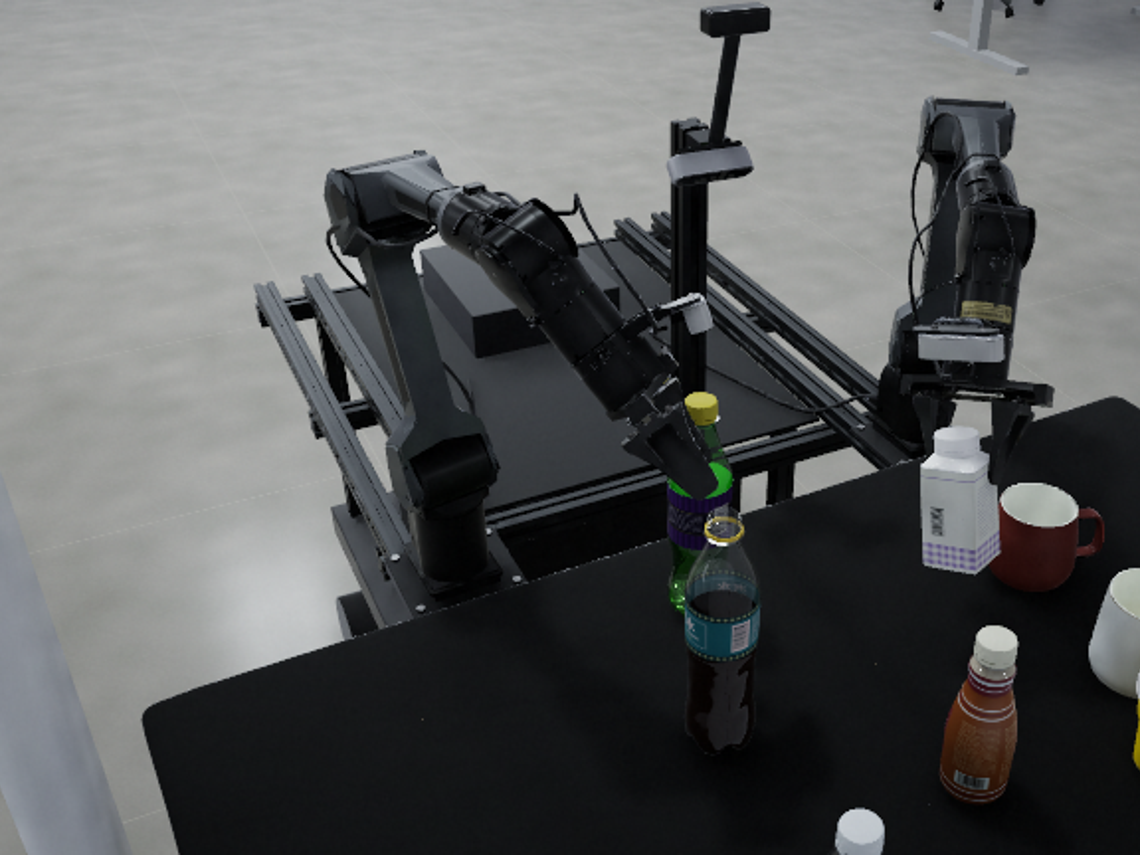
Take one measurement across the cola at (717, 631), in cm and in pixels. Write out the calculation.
Actual size ≈ 6.0 cm
Edges: (684, 631), (758, 631)
Apparent size = 758 − 684 = 74 px
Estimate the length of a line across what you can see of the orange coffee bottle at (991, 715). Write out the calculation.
Actual size ≈ 5.4 cm
Edges: (950, 710), (1016, 719)
Apparent size = √((1016 − 950)² + (719 − 710)²) = 67 px
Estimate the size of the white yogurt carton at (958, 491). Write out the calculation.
Actual size ≈ 13.4 cm
Edges: (956, 425), (962, 571)
Apparent size = √((962 − 956)² + (571 − 425)²) = 146 px
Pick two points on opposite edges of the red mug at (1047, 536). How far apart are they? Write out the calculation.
Actual size ≈ 11.1 cm
Edges: (1039, 591), (1056, 487)
Apparent size = √((1056 − 1039)² + (591 − 487)²) = 105 px
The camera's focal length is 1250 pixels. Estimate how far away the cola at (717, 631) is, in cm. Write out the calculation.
Depth = focal length × actual size / apparent size = 1250 × 6.0 / 74 = 101.4 cm
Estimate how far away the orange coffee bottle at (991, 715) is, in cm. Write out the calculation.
Depth = focal length × actual size / apparent size = 1250 × 5.4 / 67 = 100.7 cm
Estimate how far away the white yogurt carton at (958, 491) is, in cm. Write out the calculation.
Depth = focal length × actual size / apparent size = 1250 × 13.4 / 146 = 114.7 cm
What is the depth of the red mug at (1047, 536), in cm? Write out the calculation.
Depth = focal length × actual size / apparent size = 1250 × 11.1 / 105 = 132.1 cm
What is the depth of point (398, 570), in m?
1.34
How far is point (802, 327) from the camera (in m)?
1.90
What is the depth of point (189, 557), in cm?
249.1
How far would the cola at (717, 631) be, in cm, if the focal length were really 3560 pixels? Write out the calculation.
Depth = focal length × actual size / apparent size = 3560 × 6.0 / 74 = 288.6 cm
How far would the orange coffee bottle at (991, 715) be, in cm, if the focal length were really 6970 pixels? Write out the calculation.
Depth = focal length × actual size / apparent size = 6970 × 5.4 / 67 = 561.8 cm
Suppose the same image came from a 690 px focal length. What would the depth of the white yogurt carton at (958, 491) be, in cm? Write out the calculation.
Depth = focal length × actual size / apparent size = 690 × 13.4 / 146 = 63.3 cm
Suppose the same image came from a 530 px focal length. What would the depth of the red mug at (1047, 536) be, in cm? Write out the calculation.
Depth = focal length × actual size / apparent size = 530 × 11.1 / 105 = 56.0 cm
